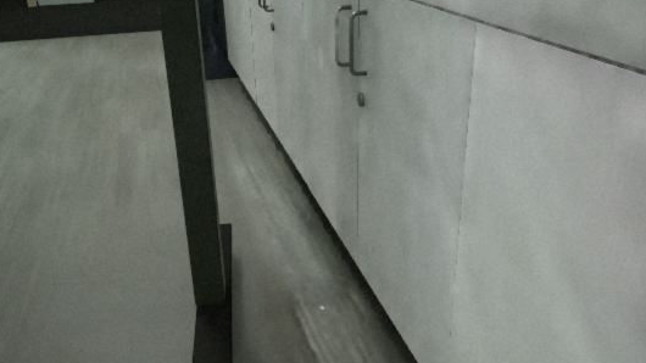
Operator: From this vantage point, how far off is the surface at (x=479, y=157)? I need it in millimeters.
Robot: 695
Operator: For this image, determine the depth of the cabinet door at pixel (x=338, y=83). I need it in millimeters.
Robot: 1208
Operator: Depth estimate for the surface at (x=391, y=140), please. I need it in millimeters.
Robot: 961
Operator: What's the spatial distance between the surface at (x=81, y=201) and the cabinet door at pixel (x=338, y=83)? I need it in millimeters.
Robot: 999
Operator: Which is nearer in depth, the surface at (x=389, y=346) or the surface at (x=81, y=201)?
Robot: surface at (x=389, y=346)
